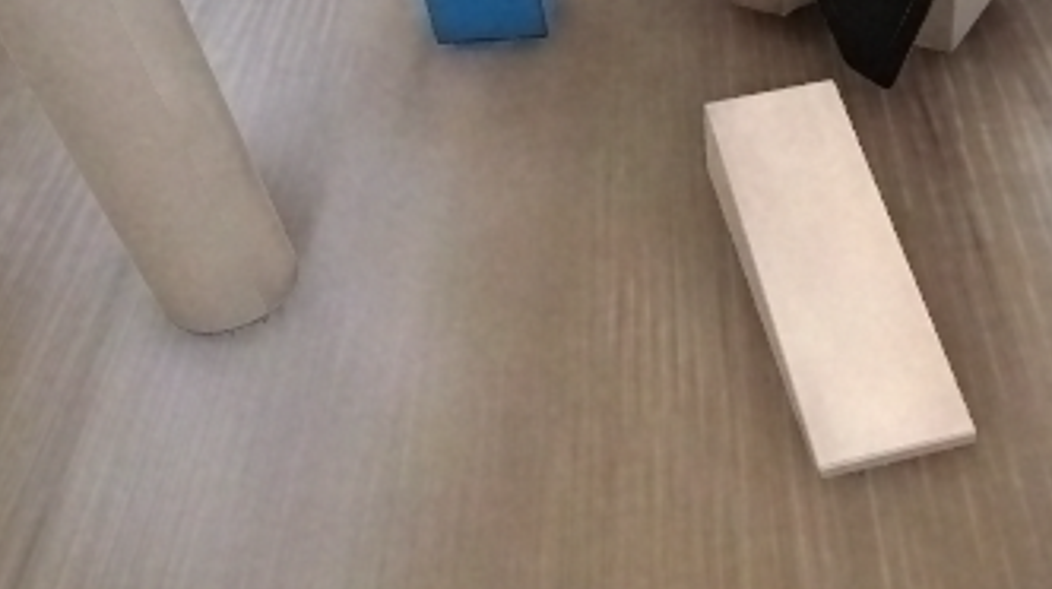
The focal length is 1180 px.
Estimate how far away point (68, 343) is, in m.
0.245
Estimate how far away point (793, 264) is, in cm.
22.6
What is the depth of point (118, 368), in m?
0.239
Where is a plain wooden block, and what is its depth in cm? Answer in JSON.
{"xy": [844, 334], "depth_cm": 21.7}
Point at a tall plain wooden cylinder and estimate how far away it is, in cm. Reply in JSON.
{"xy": [112, 61], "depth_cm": 19.7}
